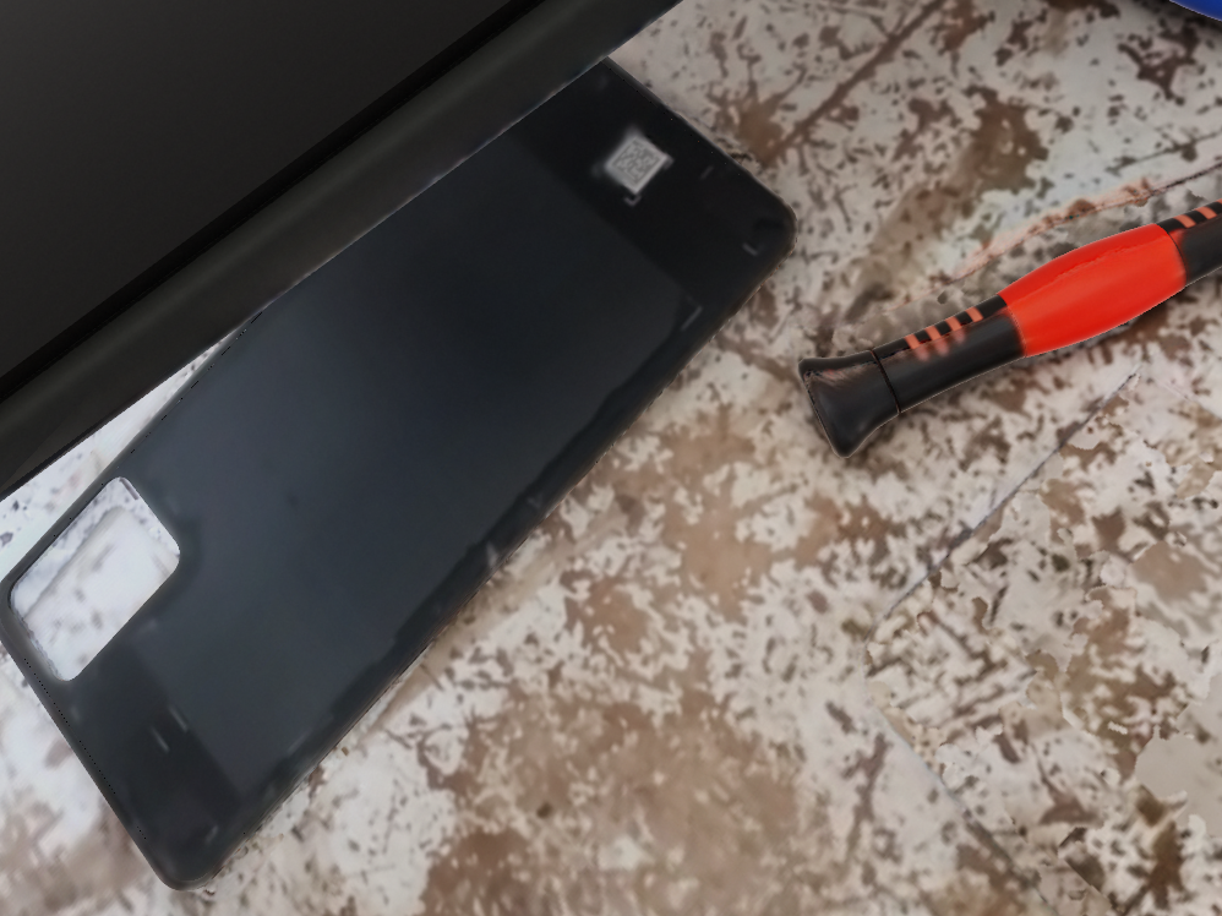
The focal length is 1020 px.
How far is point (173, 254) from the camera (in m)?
0.071
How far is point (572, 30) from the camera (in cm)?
7.3
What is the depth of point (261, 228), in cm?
7.1
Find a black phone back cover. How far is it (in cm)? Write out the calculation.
Location: (396, 481)
Endpoints: (79, 759), (678, 112)
Apparent size = sqrt((678 - 79)^2 + (759 - 112)^2) = 882 px
Real size ≈ 15.6 cm
Distance = focal length * real size / apparent size = 1020 * 15.6 / 882 = 18.0 cm
